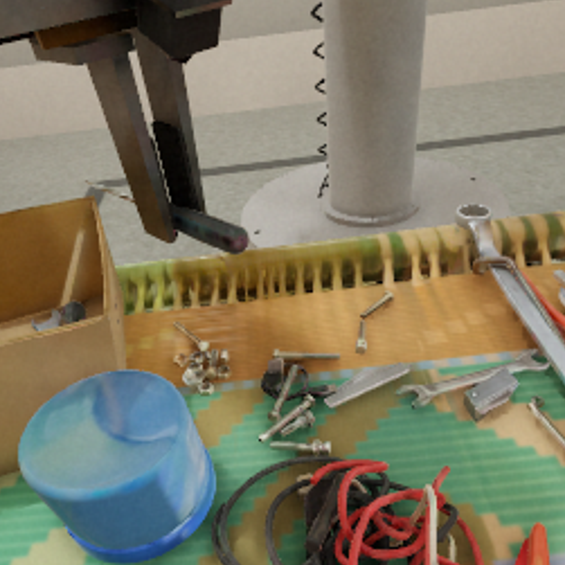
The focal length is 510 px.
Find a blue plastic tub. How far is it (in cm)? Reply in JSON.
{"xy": [145, 437], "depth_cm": 27.6}
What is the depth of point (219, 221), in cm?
25.0
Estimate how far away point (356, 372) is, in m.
0.409
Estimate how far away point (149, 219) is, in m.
0.269
